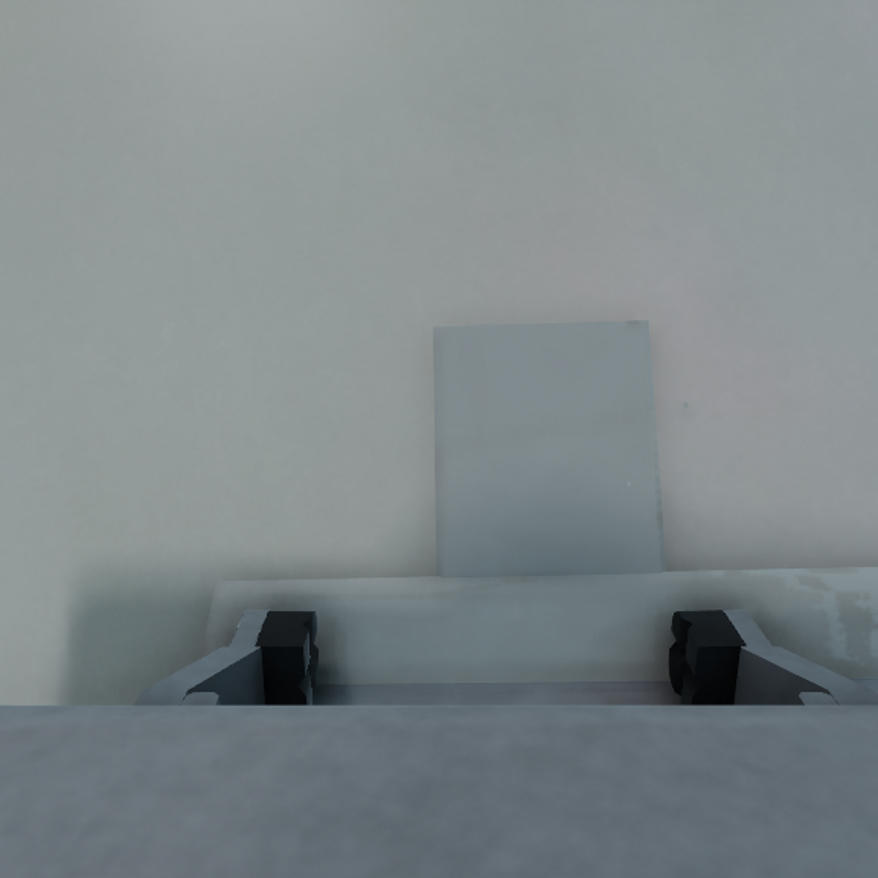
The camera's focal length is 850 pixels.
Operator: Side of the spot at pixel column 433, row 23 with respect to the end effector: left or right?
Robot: Pretty sure it's left.
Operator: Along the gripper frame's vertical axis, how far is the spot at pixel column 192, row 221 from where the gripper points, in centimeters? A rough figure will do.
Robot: Shift 8 centimetres up.
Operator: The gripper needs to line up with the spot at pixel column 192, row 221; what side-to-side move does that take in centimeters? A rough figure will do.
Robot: About 7 centimetres left.
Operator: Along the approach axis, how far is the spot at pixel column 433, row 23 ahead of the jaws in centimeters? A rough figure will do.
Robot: 8 centimetres or so.
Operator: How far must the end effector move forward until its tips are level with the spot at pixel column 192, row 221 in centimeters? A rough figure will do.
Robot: Looks like 6 centimetres.
